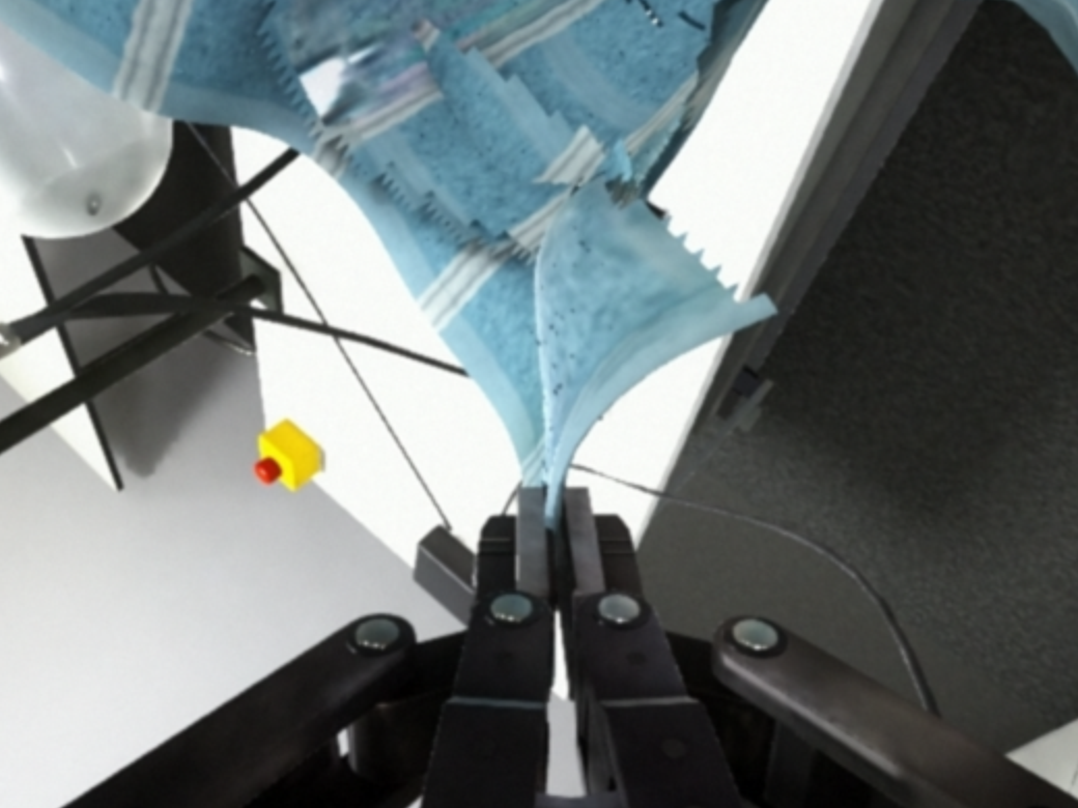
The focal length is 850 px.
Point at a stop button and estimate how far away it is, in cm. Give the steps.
Position in the image: (289, 442)
Edges: (261, 433), (308, 480)
Apparent size = sqrt((308 - 261)**2 + (480 - 433)**2) = 66 px
Physical size ~ 10.8 cm
Depth = focal length * physical size / apparent size = 850 * 10.8 / 66 = 139.1 cm
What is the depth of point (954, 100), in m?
1.170
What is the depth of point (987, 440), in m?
1.431
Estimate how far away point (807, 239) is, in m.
1.132
